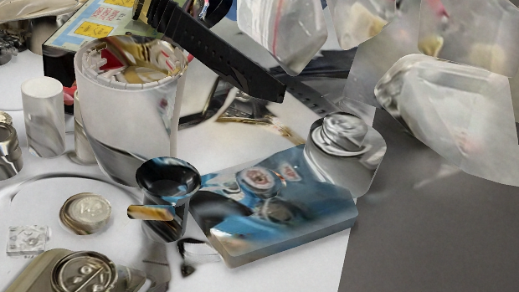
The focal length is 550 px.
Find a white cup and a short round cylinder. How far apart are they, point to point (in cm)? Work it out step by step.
White cup: pixel (137, 94), depth: about 29.6 cm
Short round cylinder: pixel (78, 215), depth: about 32.2 cm
Gap across the image: about 7.5 cm
Depth gap = 32.2 - 29.6 = 2.6 cm
Distance = sqrt(gap across the image^2 + depth gap^2) = sqrt(7.5^2 + 2.6^2) = 7.9 cm
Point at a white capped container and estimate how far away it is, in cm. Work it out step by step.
Position in the image: (44, 111)
Opposite edges: (40, 76), (49, 157)
Span in the image = sqrt((49 - 40)^2 + (157 - 76)^2) = 81 px
True span: about 5.3 cm
Depth = focal length * true span / span in the image = 550 * 5.3 / 81 = 36.0 cm
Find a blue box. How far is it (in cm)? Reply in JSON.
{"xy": [251, 196], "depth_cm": 35.4}
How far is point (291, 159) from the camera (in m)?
0.387
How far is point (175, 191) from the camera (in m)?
0.320
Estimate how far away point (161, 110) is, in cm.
31.1
